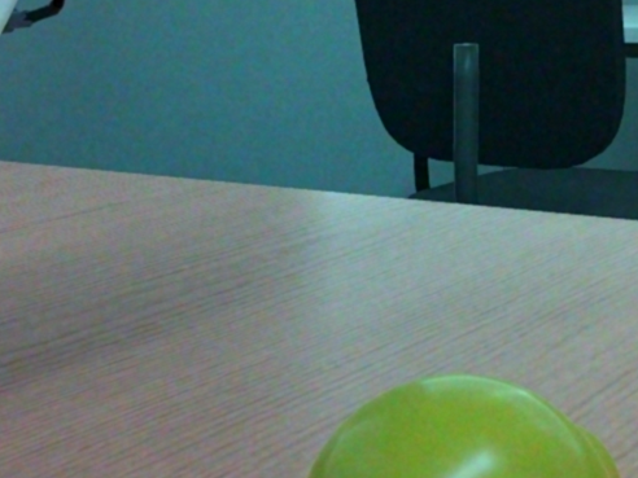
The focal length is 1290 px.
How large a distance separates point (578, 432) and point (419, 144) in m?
1.84

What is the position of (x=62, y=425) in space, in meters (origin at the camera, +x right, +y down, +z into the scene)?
(-0.087, 0.063, 0.433)

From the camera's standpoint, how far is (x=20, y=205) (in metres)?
0.85

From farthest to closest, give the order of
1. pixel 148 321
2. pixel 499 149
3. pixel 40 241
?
pixel 499 149 → pixel 40 241 → pixel 148 321

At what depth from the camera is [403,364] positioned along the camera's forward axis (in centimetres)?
48.0

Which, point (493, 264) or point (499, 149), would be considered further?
point (499, 149)

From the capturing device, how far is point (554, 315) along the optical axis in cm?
53.4

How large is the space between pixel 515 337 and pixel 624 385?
69mm

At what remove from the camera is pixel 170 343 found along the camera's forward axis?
52.1cm

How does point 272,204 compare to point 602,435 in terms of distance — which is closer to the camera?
point 602,435

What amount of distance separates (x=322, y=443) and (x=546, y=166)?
157.7cm

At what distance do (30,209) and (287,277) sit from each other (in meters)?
0.28

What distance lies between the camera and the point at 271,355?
19.65 inches

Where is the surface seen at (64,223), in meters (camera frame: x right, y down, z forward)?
(-0.155, -0.009, 0.782)

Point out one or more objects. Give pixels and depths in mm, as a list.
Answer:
- yellow green pear (450, 464): 238 mm

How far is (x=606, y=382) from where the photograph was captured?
0.45m

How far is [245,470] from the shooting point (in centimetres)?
38.7

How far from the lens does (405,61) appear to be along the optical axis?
2046 millimetres
